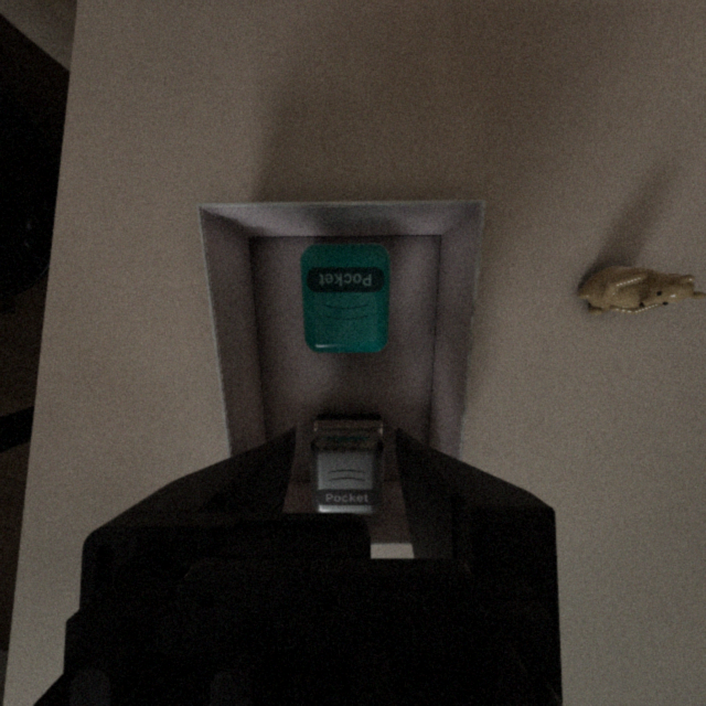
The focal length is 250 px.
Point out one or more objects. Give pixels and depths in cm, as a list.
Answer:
- teal case (334, 291): 10.9 cm
- grey case (356, 450): 12.6 cm
- beige bear figurine (613, 292): 13.1 cm

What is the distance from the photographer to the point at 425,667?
40 millimetres

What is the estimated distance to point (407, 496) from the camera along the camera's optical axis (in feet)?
0.359

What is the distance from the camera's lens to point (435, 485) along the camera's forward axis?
0.079 m

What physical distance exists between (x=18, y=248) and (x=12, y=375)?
789 millimetres

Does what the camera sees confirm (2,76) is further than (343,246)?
Yes

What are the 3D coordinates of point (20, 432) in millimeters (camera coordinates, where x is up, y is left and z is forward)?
(-60, 251, 187)

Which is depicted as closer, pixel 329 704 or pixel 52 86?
pixel 329 704

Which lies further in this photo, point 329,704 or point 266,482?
point 266,482

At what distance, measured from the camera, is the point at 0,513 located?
3.488 feet

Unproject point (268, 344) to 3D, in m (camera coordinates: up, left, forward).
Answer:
(0.005, 0.053, 0.155)

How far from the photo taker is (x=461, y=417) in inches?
4.60

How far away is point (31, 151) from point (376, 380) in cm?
85.7

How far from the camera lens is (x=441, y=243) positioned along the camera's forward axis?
0.141m

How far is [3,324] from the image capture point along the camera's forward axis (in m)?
0.898

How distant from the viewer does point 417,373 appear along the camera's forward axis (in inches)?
6.23

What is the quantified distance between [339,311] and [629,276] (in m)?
0.146

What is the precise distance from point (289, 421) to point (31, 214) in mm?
751
